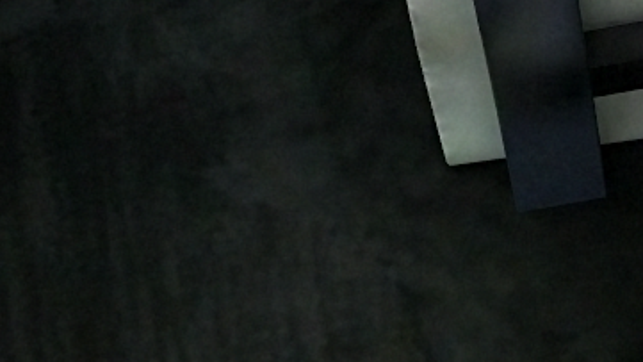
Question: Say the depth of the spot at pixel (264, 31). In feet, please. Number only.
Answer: 8.1

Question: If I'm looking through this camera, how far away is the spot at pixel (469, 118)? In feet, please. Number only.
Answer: 7.6

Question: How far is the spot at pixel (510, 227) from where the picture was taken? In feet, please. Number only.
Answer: 7.7

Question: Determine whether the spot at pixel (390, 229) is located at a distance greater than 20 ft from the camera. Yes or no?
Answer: no

